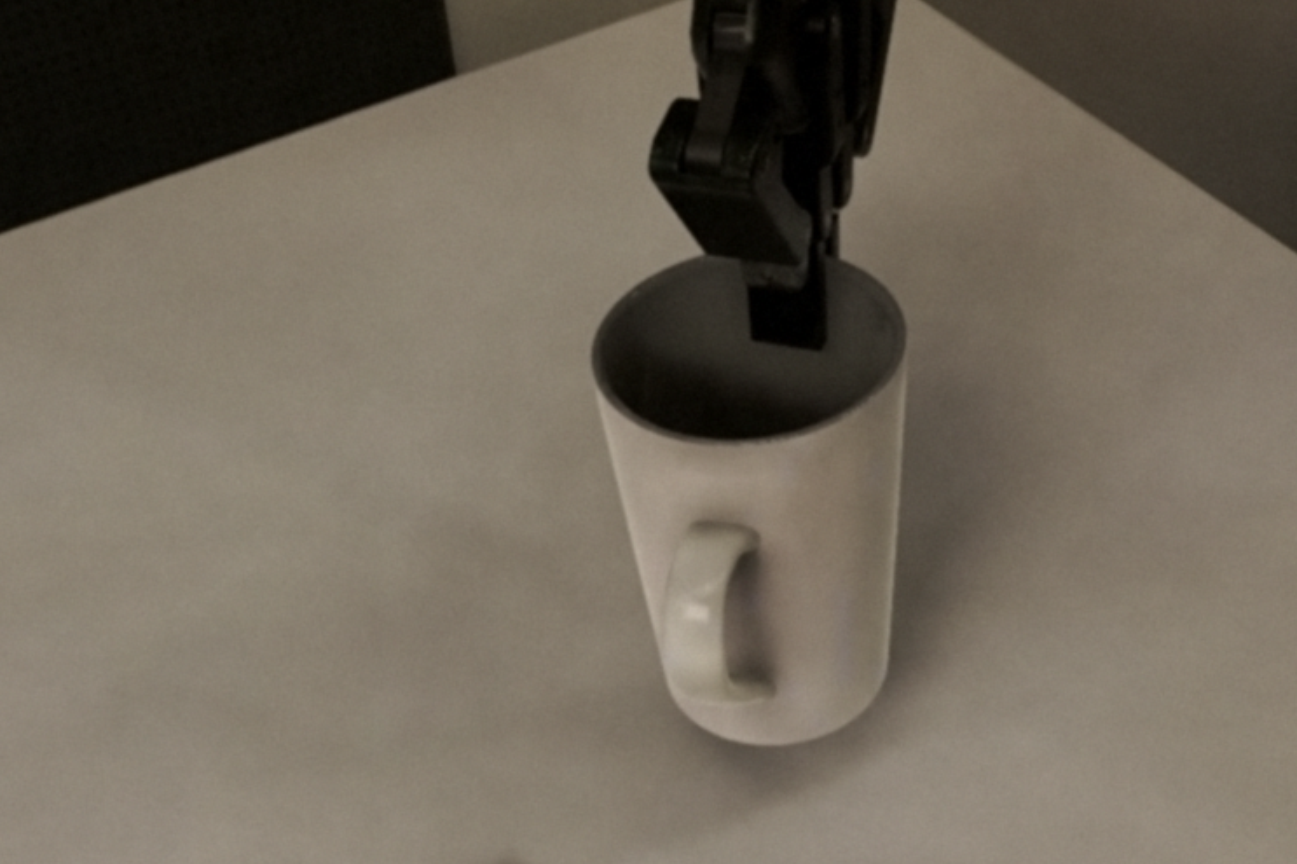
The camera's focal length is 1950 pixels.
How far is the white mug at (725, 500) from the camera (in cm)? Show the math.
Real size ≈ 7.6 cm
Opposite edges: (621, 500), (898, 500)
Size in pixels = 898 - 621 = 277 px
Depth = focal length · real size / size in pixels = 1950 · 7.6 / 277 = 53.5 cm
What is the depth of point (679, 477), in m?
0.508
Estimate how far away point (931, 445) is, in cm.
73.3
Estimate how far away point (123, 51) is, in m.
1.158
